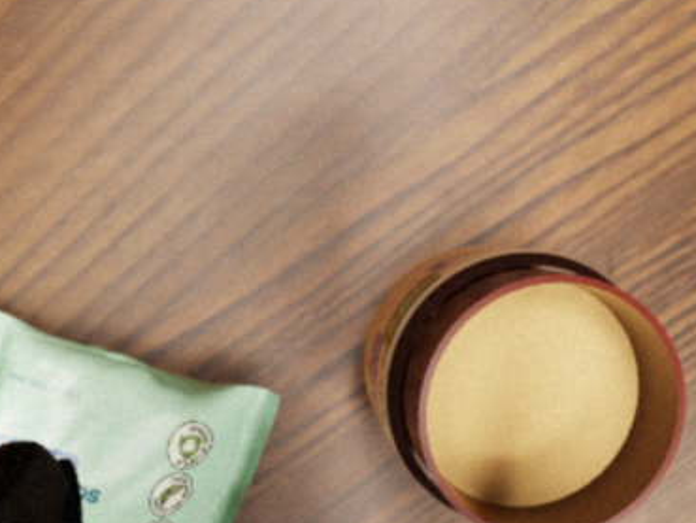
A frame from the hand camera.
- longest side of the open cylindrical container near column 555, row 388 (metres): 0.085
- sensor-to-open cylindrical container near column 555, row 388 distance (metres): 0.217
- the open cylindrical container near column 555, row 388 aperture needed (metres): 0.059
